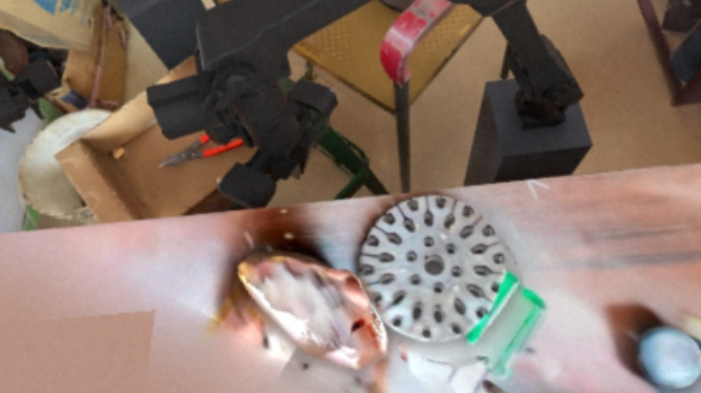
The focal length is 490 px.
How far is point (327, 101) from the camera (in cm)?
63.0
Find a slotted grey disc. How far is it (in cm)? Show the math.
Pixel: (470, 279)
Edge pixels: (380, 317), (482, 215)
Size in the image = sqrt((482 - 380)^2 + (317 - 215)^2) = 144 px
Physical size: about 12.2 cm
Distance from the camera = focal length * physical size / size in the image = 490 * 12.2 / 144 = 41.5 cm
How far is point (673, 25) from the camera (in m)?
1.31
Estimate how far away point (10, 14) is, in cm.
106.2
